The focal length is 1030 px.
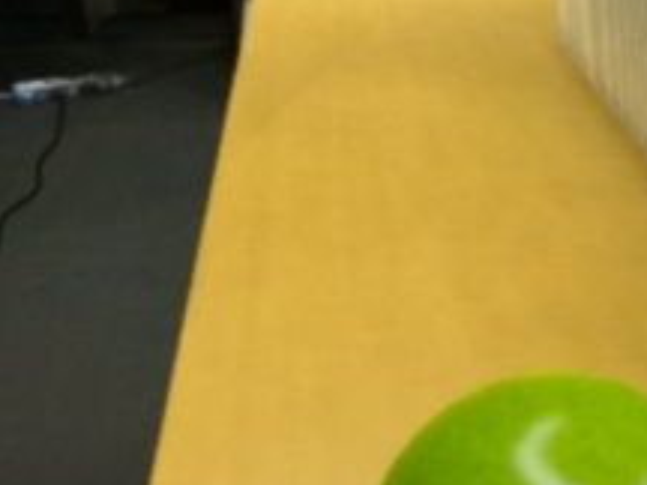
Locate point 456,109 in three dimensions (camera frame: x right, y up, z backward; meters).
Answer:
(0.061, 0.061, -0.463)

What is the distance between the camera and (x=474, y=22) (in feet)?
1.928

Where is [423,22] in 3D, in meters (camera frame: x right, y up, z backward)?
(0.059, 0.127, -0.591)

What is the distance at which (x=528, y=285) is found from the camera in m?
0.321

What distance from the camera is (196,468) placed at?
25.6 centimetres

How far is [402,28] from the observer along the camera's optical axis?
1.906 feet

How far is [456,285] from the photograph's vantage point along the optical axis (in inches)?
12.76

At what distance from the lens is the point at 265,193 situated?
1.290 feet

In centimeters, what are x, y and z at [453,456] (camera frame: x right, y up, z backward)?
(2.0, -3.2, -15.7)

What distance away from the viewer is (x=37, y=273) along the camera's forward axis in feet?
6.323

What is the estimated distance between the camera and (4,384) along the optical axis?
162.8 cm

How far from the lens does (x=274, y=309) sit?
0.318 m
